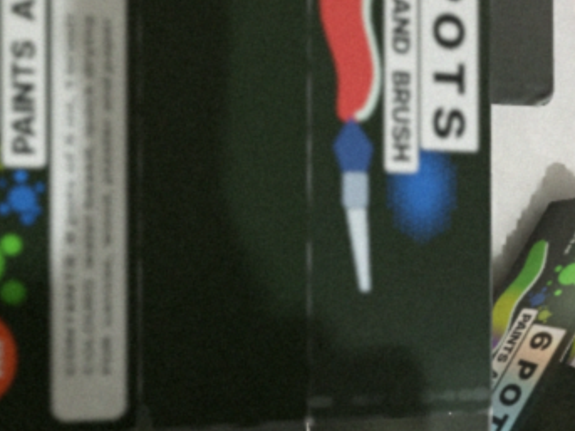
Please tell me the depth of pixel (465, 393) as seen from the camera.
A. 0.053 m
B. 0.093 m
B
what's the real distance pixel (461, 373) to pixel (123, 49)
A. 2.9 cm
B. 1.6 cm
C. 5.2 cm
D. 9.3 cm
D
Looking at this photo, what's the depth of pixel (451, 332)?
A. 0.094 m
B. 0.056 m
A
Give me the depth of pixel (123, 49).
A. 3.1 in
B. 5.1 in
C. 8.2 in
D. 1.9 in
A
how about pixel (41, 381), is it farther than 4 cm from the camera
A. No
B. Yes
B
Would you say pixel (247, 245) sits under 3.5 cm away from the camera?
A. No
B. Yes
A
